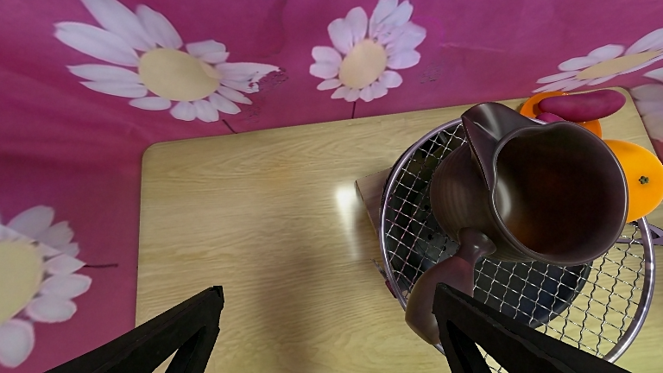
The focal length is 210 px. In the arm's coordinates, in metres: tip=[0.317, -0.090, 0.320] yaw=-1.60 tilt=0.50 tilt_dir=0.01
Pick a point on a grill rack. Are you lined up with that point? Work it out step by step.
Grill rack: pixel (648, 245)
Spot straight below the gripper: (331, 242)
Error right in the image ≈ 0.305 m
Error up in the image ≈ 0.011 m
Image right, in the arm's axes = (cos(yaw), sin(yaw)) = (cos(-1.60), sin(-1.60)) = (-0.029, -1.000)
Image up, in the arm's axes = (-sin(yaw), cos(yaw)) = (1.000, -0.029)
Move = error right * image right + error up * image up = 0.305 * (-0.029, -1.000) + 0.011 * (1.000, -0.029) = (0.002, -0.305) m
Target = tip + move = (0.317, -0.090) + (0.002, -0.305) = (0.319, -0.395) m
Length of the move = sqrt(0.002^2 + (-0.305)^2) = 0.305 m
Lined up (within 0.02 m)? 0.305 >= 0.02, so no
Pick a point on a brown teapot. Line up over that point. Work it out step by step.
Brown teapot: pixel (528, 174)
Spot straight below the gripper: (331, 242)
Error right in the image ≈ 0.191 m
Error up in the image ≈ 0.078 m
Image right, in the arm's axes = (cos(yaw), sin(yaw)) = (cos(-1.60), sin(-1.60)) = (-0.029, -1.000)
Image up, in the arm's axes = (-sin(yaw), cos(yaw)) = (1.000, -0.029)
Move = error right * image right + error up * image up = 0.191 * (-0.029, -1.000) + 0.078 * (1.000, -0.029) = (0.072, -0.193) m
Target = tip + move = (0.317, -0.090) + (0.072, -0.193) = (0.389, -0.283) m
Length of the move = sqrt(0.072^2 + (-0.193)^2) = 0.206 m
Lined up to begin with (within 0.02 m)? 0.206 >= 0.02, so no
